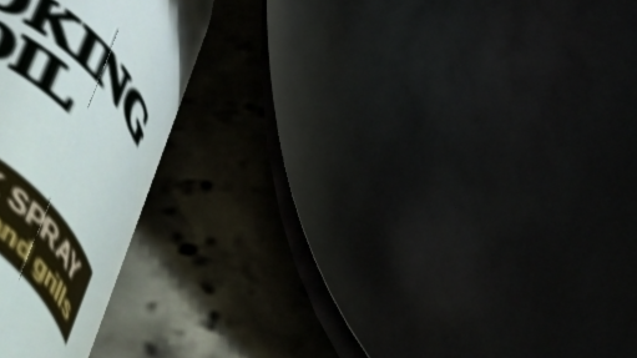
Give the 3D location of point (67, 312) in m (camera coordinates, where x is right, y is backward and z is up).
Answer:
(-0.028, -0.278, -0.015)

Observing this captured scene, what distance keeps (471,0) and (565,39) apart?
0.049ft

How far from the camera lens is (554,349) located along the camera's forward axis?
0.279 meters

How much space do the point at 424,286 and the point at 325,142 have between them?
2.6 cm

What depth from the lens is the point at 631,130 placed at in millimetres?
256

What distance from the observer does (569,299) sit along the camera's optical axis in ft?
0.899

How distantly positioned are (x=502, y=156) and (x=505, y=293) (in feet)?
0.057

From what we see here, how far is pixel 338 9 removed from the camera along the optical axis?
0.990 feet

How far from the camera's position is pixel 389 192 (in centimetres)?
29.3

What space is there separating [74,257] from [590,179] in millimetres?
59

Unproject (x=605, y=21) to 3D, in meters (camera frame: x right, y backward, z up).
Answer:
(0.029, -0.252, 0.016)

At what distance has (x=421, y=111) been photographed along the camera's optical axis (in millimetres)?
282

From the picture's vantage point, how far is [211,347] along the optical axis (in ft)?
1.075

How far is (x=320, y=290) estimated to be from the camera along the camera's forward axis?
0.317m

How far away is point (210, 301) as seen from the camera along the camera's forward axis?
33.3cm

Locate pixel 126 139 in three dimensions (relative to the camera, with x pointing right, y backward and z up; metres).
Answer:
(-0.023, -0.295, 0.005)
